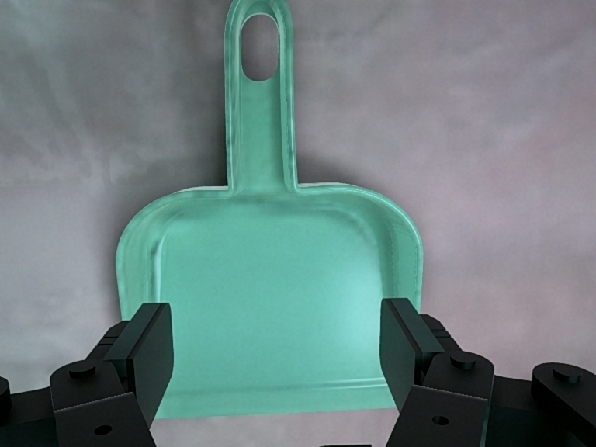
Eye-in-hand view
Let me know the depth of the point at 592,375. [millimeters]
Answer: Close to 102 millimeters.
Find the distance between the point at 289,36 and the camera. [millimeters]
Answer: It's roughly 203 millimeters from the lens.
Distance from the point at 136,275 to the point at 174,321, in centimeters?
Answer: ~3.4 centimeters
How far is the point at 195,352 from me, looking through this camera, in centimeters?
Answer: Close to 27.2 centimeters.
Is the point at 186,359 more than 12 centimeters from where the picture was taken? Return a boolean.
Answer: true
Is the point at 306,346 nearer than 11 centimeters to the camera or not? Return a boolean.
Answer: false
